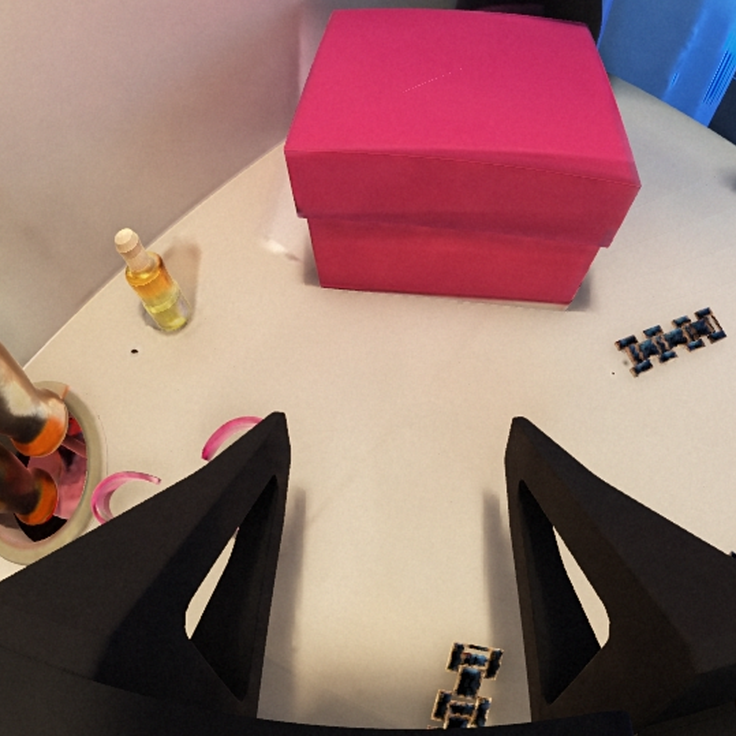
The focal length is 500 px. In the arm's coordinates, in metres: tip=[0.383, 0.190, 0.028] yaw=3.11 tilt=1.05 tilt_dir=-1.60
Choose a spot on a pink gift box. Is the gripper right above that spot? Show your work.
Pink gift box: at (413, 273)
Going straight down, the gripper lands at: (396, 481)
Error right in the image ~ 0.005 m
Error up in the image ~ 0.073 m
Image right, in the arm's axes = (cos(yaw), sin(yaw)) = (cos(3.11), sin(3.11)) = (-1.000, 0.032)
Image up, in the arm's axes = (-sin(yaw), cos(yaw)) = (-0.032, -1.000)
Move = error right * image right + error up * image up = 0.005 * (-1.000, 0.032) + 0.073 * (-0.032, -1.000) = (-0.007, -0.073) m
Target = tip + move = (0.383, 0.190) + (-0.007, -0.073) = (0.376, 0.117) m
Distance to move = sqrt((-0.007)**2 + (-0.073)**2) = 0.073 m
Lined up (within 0.02 m)? 0.073 >= 0.02, so no
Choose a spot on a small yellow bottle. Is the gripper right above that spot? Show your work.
Small yellow bottle: at (160, 294)
Going straight down, the gripper lands at: (396, 481)
Error right in the image ~ -0.087 m
Error up in the image ~ 0.057 m
Image right, in the arm's axes = (cos(yaw), sin(yaw)) = (cos(3.11), sin(3.11)) = (-1.000, 0.032)
Image up, in the arm's axes = (-sin(yaw), cos(yaw)) = (-0.032, -1.000)
Move = error right * image right + error up * image up = -0.087 * (-1.000, 0.032) + 0.057 * (-0.032, -1.000) = (0.085, -0.060) m
Target = tip + move = (0.383, 0.190) + (0.085, -0.060) = (0.468, 0.130) m
Distance to move = sqrt(0.085**2 + (-0.060)**2) = 0.104 m
Lined up (within 0.02 m)? 0.104 >= 0.02, so no
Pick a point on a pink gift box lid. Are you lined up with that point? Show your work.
Pink gift box lid: at (448, 145)
Going straight down, the gripper lands at: (396, 481)
Error right in the image ~ 0.013 m
Error up in the image ~ 0.075 m
Image right, in the arm's axes = (cos(yaw), sin(yaw)) = (cos(3.11), sin(3.11)) = (-1.000, 0.032)
Image up, in the arm's axes = (-sin(yaw), cos(yaw)) = (-0.032, -1.000)
Move = error right * image right + error up * image up = 0.013 * (-1.000, 0.032) + 0.075 * (-0.032, -1.000) = (-0.015, -0.075) m
Target = tip + move = (0.383, 0.190) + (-0.015, -0.075) = (0.368, 0.115) m
Distance to move = sqrt((-0.015)**2 + (-0.075)**2) = 0.076 m
Lined up (within 0.02 m)? 0.076 >= 0.02, so no
